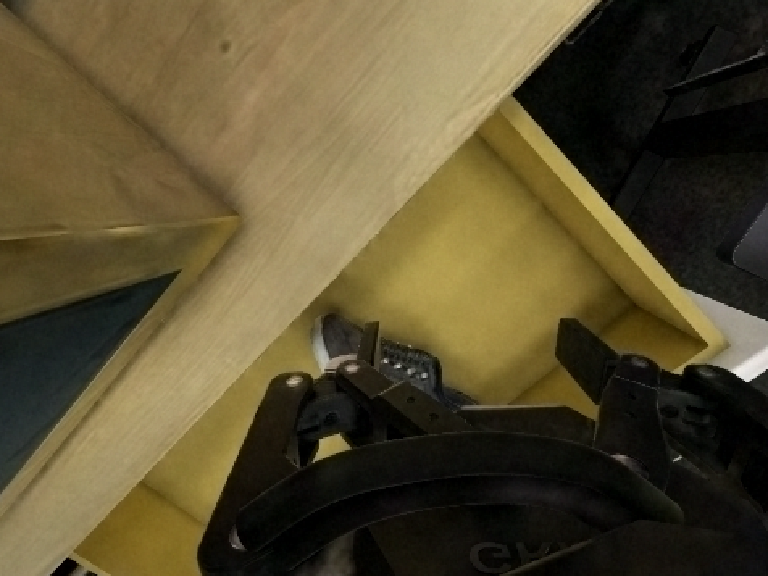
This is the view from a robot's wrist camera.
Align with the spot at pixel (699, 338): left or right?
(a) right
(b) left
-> (a)
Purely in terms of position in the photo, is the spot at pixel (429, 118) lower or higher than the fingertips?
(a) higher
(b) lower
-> (a)
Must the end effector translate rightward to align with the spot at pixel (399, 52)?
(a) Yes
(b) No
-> (b)
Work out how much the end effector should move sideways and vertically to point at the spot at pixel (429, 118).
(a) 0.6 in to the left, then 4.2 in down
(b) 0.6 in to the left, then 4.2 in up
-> (b)
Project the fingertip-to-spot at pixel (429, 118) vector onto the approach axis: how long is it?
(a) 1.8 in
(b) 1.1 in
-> (a)
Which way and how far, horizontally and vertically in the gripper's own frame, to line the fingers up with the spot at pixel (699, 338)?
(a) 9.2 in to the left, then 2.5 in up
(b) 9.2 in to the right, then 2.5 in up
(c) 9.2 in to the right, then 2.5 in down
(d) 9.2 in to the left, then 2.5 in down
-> (c)
